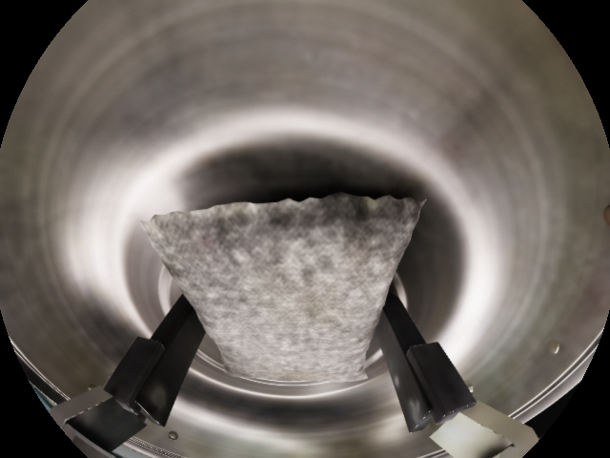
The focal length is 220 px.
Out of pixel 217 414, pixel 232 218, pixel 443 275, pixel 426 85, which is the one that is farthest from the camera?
pixel 217 414

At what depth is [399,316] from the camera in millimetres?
69

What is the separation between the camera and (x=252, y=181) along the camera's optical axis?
66mm

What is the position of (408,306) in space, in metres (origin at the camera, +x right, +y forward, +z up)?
(0.050, 0.092, -0.037)

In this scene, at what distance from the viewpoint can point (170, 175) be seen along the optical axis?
0.209 ft

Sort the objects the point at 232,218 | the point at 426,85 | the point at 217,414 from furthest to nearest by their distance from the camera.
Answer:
the point at 217,414, the point at 232,218, the point at 426,85

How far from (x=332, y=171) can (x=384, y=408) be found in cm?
17.6

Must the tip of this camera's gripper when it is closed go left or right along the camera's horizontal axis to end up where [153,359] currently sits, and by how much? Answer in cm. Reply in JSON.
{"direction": "left", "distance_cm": 3.6}

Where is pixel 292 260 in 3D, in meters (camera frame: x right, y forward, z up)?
(-0.004, 0.061, -0.009)

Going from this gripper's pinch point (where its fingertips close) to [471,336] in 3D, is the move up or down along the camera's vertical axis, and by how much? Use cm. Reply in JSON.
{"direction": "down", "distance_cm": 2.8}

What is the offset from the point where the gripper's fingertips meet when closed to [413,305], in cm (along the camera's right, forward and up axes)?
(5.9, 0.3, -0.3)

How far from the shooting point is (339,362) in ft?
0.291

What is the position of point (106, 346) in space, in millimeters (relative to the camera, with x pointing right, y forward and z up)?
(-128, 83, -76)

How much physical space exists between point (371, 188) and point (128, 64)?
77mm

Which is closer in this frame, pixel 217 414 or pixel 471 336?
pixel 471 336

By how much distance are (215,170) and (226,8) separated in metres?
0.048

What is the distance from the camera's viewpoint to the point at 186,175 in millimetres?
64

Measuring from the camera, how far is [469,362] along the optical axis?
89 mm

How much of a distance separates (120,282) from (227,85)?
0.111 m

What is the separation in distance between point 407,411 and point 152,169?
11.2cm

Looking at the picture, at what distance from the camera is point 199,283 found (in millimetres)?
63

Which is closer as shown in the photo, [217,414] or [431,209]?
[431,209]

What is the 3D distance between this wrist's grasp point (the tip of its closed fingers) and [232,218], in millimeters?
50

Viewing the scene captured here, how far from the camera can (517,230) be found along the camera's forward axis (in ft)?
0.175

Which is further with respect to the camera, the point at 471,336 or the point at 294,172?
the point at 471,336

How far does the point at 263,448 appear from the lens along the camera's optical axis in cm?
11.3

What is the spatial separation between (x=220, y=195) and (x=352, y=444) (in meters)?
0.202
